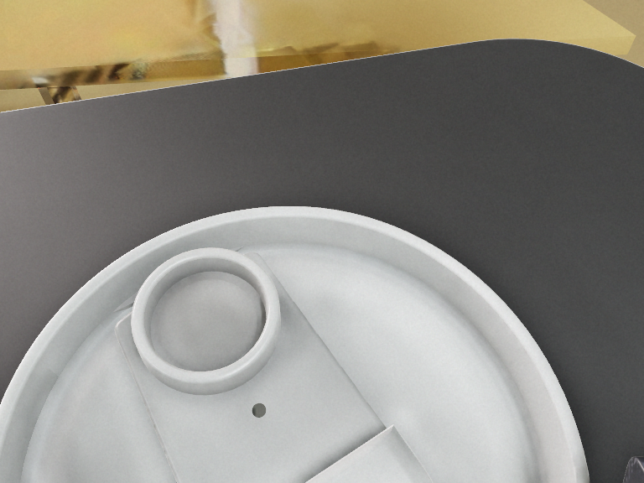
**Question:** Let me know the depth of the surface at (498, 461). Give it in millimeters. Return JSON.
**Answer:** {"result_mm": 95}

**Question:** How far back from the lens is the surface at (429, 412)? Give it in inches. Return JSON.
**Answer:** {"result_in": 4}

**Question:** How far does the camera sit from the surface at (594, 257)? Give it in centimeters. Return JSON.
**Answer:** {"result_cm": 13}

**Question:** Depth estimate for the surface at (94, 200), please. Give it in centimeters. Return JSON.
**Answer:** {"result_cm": 14}

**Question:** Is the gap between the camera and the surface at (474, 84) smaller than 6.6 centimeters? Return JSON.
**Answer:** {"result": false}

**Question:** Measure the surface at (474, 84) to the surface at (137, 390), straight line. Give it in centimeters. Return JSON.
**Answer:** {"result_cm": 12}

